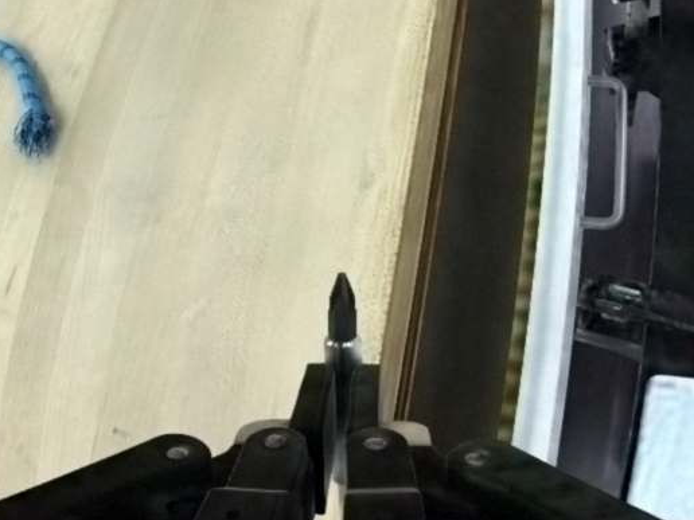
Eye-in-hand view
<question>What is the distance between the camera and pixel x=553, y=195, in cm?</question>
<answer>31.1 cm</answer>
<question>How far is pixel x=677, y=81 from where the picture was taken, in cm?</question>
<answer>38.1 cm</answer>
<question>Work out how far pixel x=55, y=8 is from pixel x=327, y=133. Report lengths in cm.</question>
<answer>28.4 cm</answer>
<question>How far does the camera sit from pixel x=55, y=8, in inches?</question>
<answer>17.0 in</answer>
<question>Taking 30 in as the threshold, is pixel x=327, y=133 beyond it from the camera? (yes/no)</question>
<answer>no</answer>
